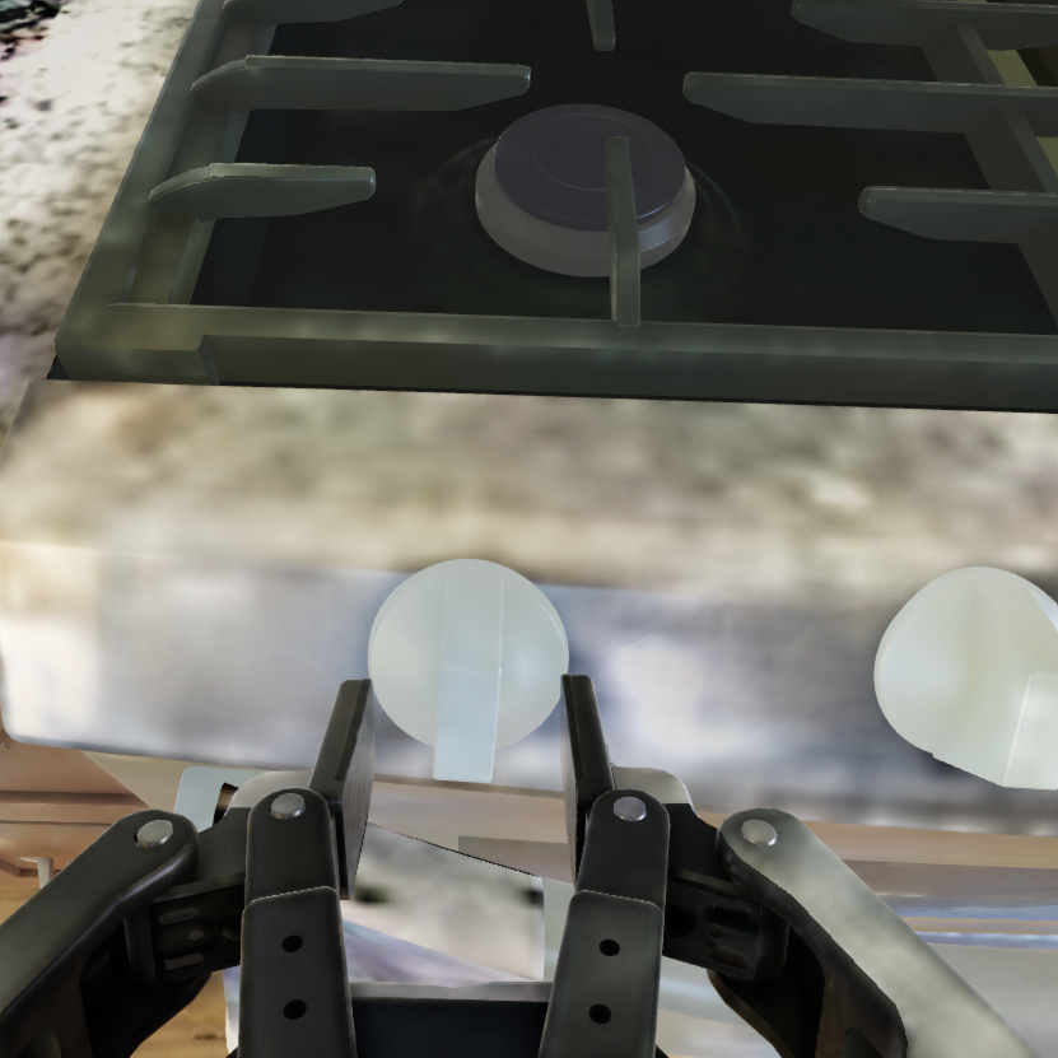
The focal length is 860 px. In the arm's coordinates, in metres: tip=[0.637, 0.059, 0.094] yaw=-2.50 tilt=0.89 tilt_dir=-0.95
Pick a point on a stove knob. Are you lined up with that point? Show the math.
Stove knob: pixel (495, 639)
Spot straight below the gripper: (466, 728)
Offset right in the image ~ 0.005 m
Offset up in the image ~ 0.017 m
Image right, in the arm's axes = (cos(yaw), sin(yaw)) = (cos(-2.50), sin(-2.50)) = (-0.801, -0.598)
Image up, in the arm's axes = (-sin(yaw), cos(yaw)) = (0.598, -0.801)
Move = offset right * image right + offset up * image up = 0.005 * (-0.801, -0.598) + 0.017 * (0.598, -0.801) = (0.006, -0.017) m
Goal = tip + move = (0.637, 0.059) + (0.006, -0.017) = (0.643, 0.042) m
Distance to move = sqrt(0.006**2 + (-0.017)**2) = 0.018 m
Lined up (within 0.02 m)? 0.018 < 0.02, so yes
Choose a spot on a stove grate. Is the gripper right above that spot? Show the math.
Stove grate: pixel (209, 113)
Spot straight below the gripper: (466, 728)
Offset right in the image ~ -0.094 m
Offset up in the image ~ 0.209 m
Image right, in the arm's axes = (cos(yaw), sin(yaw)) = (cos(-2.50), sin(-2.50)) = (-0.801, -0.598)
Image up, in the arm's axes = (-sin(yaw), cos(yaw)) = (0.598, -0.801)
Move = offset right * image right + offset up * image up = -0.094 * (-0.801, -0.598) + 0.209 * (0.598, -0.801) = (0.200, -0.111) m
Goal = tip + move = (0.637, 0.059) + (0.200, -0.111) = (0.837, -0.052) m
Distance to move = sqrt(0.200**2 + (-0.111)**2) = 0.229 m
Lined up (within 0.02 m)? 0.229 >= 0.02, so no
